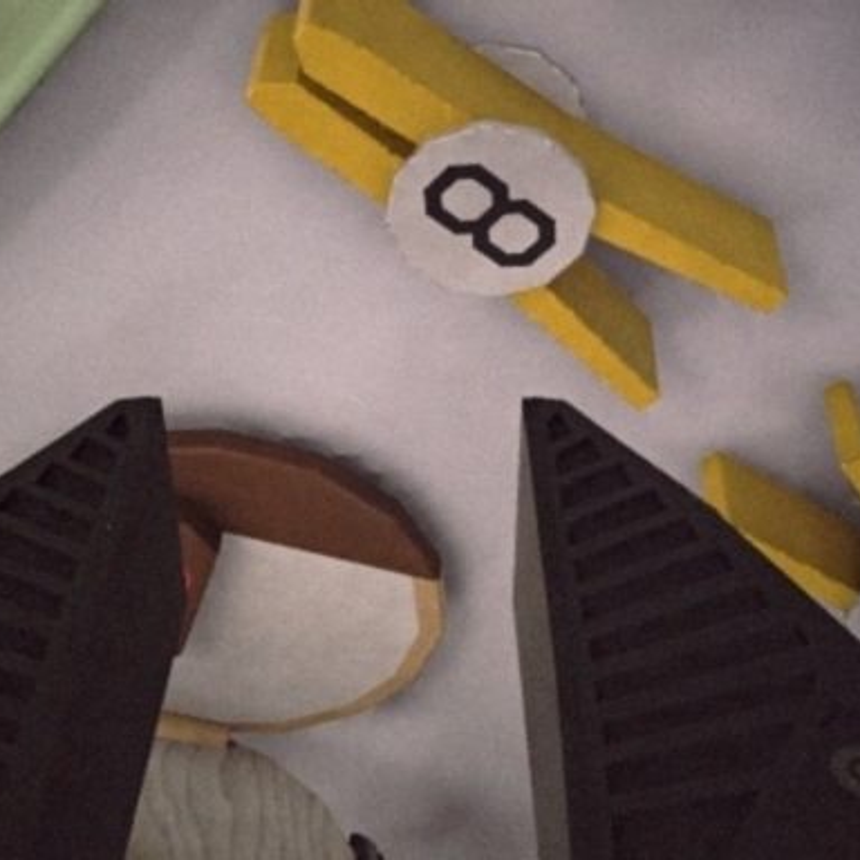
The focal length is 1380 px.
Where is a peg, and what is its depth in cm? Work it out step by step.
Position in the image: (444, 124)
Opposite edges: (436, 282), (579, 88)
Size in pixels = sqrt((579 - 436)**2 + (282 - 88)**2) = 241 px
Real size ~ 3.2 cm
Distance from the camera = focal length * real size / size in pixels = 1380 * 3.2 / 241 = 18.3 cm
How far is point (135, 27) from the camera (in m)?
0.181
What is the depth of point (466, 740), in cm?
30.2
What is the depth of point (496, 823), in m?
0.328
